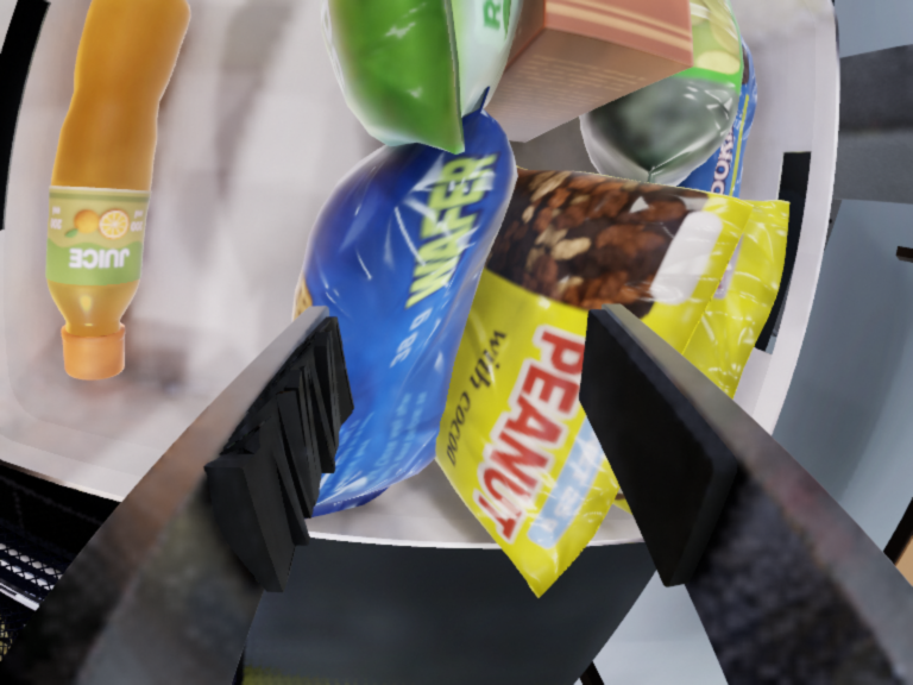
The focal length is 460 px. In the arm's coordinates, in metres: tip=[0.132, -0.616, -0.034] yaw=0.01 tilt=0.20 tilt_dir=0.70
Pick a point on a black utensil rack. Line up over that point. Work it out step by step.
Black utensil rack: pixel (36, 550)
Going straight down, the gripper lands at: (444, 323)
Error right in the picture ≈ -0.279 m
Error up in the picture ≈ -0.164 m
Picture right, in the arm's axes = (cos(yaw), sin(yaw)) = (cos(0.01), sin(0.01)) = (1.000, 0.010)
Picture up, in the arm's axes = (-sin(yaw), cos(yaw)) = (-0.010, 1.000)
Move = error right · picture right + error up · picture up = -0.279 · (1.000, 0.010) + (-0.164) · (-0.010, 1.000) = (-0.277, -0.167) m
Target = tip + move = (0.132, -0.616) + (-0.277, -0.167) = (-0.145, -0.783) m
Distance to move = √((-0.277)² + (-0.167)²) = 0.323 m
Lined up to begin with (within 0.02 m)? 0.323 ≥ 0.02, so no
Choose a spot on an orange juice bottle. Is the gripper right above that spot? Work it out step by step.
Orange juice bottle: pixel (89, 177)
Going straight down, the gripper lands at: (444, 323)
Error right in the picture ≈ -0.125 m
Error up in the picture ≈ 0.052 m
Picture right, in the arm's axes = (cos(yaw), sin(yaw)) = (cos(0.01), sin(0.01)) = (1.000, 0.010)
Picture up, in the arm's axes = (-sin(yaw), cos(yaw)) = (-0.010, 1.000)
Move = error right · picture right + error up · picture up = -0.125 · (1.000, 0.010) + 0.052 · (-0.010, 1.000) = (-0.126, 0.051) m
Target = tip + move = (0.132, -0.616) + (-0.126, 0.051) = (0.006, -0.565) m
Distance to move = √((-0.126)² + 0.051²) = 0.136 m
Lined up (within 0.02 m)? 0.136 ≥ 0.02, so no
